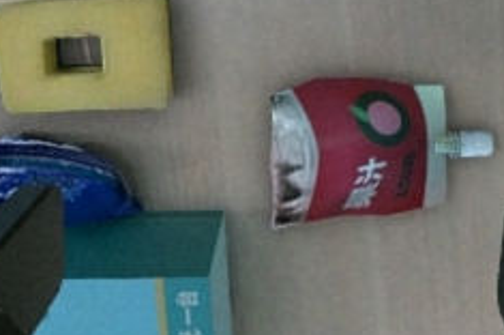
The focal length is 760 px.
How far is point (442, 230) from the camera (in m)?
0.480
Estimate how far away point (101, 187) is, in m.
0.444
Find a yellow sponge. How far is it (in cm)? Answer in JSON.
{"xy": [31, 22], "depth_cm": 43.1}
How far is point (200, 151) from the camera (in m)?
0.473
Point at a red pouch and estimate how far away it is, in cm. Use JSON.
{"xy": [327, 125], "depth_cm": 44.3}
